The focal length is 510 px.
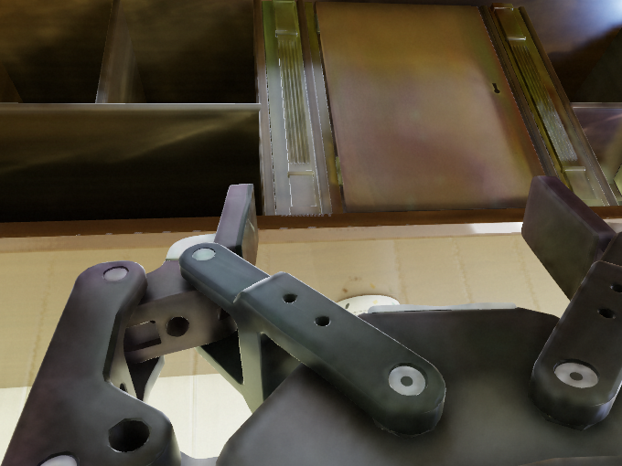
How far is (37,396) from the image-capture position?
8.1 cm

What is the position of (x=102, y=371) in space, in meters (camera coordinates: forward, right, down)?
(0.086, -0.035, 0.023)

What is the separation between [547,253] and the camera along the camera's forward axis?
0.147 meters

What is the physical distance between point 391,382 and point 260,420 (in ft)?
0.069

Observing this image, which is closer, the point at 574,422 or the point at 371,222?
the point at 574,422

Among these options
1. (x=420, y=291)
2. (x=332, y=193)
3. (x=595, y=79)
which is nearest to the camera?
(x=332, y=193)

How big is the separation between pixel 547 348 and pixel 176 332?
7.7 centimetres

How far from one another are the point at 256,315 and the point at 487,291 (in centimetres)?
35.4

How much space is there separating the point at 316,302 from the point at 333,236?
0.739ft

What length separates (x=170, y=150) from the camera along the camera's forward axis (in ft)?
1.345

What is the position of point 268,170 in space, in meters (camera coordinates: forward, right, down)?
(0.351, -0.029, -0.043)

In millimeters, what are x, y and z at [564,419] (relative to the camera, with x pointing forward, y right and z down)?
(75, 37, 28)

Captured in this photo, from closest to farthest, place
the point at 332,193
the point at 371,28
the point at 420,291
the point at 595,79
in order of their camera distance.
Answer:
the point at 332,193, the point at 420,291, the point at 371,28, the point at 595,79

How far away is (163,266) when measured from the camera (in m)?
0.122

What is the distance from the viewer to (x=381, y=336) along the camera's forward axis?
85 millimetres

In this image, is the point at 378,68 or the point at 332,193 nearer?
the point at 332,193

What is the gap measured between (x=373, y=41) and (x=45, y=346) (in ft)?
1.221

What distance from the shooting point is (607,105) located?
0.415 meters

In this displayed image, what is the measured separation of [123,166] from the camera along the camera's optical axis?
0.422m

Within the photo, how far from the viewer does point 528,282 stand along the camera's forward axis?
404mm

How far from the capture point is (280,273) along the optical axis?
102mm

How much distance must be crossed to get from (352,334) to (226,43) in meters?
0.452

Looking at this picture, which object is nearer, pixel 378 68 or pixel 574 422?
pixel 574 422
